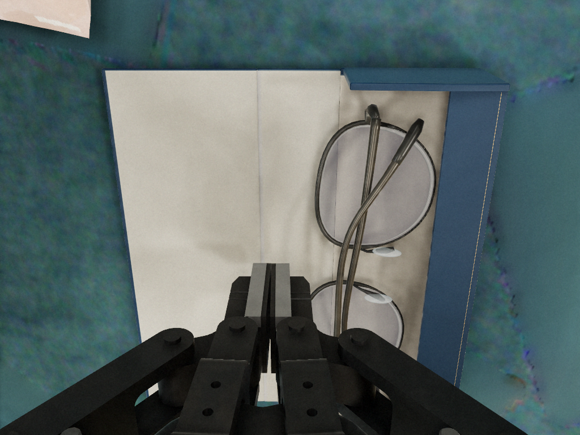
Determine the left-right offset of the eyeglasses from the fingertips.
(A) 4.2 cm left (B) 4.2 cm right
B

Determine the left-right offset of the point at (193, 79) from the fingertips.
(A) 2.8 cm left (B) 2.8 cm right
A

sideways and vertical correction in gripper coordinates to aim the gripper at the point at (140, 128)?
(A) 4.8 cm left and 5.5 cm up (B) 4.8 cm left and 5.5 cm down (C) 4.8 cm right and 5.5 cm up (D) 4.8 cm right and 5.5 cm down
A

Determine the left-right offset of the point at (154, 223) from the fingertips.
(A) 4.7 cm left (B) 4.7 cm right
A

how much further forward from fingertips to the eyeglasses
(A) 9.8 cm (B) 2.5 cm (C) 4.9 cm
B

